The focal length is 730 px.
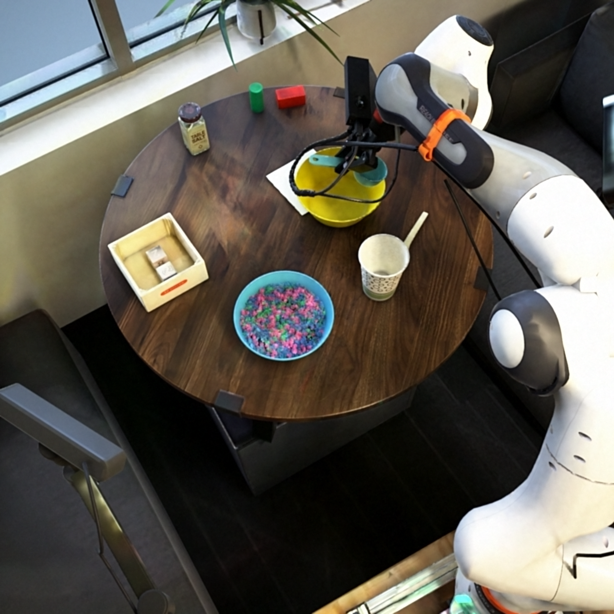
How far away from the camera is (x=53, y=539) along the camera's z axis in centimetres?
176.0

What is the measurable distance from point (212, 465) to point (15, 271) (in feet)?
2.711

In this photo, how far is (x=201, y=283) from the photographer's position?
1369 mm

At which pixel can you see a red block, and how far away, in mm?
(288, 97), 1541 mm

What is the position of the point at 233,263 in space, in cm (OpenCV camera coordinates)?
(-14.1, -8.3, 138.8)

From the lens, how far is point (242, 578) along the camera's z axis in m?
2.118

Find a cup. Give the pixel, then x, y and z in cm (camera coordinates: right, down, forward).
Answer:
[381,275], at (14.0, -6.0, 136.5)

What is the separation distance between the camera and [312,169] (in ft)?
4.714

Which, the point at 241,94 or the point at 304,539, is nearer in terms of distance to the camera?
the point at 241,94

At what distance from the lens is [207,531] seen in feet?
7.150

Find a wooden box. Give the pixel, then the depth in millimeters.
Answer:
(171, 233), 1407 millimeters

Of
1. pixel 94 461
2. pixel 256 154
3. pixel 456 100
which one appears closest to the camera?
pixel 94 461

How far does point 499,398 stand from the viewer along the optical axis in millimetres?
2347

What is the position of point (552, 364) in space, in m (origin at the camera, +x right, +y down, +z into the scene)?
(0.273, 0.064, 0.804)

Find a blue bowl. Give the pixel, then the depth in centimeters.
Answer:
[259,282], 130.2 centimeters

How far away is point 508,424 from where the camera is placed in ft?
7.573

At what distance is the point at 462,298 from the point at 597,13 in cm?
127.8

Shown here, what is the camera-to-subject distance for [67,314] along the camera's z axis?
2.376 m

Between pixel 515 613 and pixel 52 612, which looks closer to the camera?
pixel 515 613

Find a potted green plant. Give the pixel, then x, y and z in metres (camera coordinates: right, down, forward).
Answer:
(256, 18), at (-0.128, -0.732, 1.839)

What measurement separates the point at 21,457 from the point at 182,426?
57.8 centimetres

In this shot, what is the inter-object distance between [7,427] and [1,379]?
14.1cm
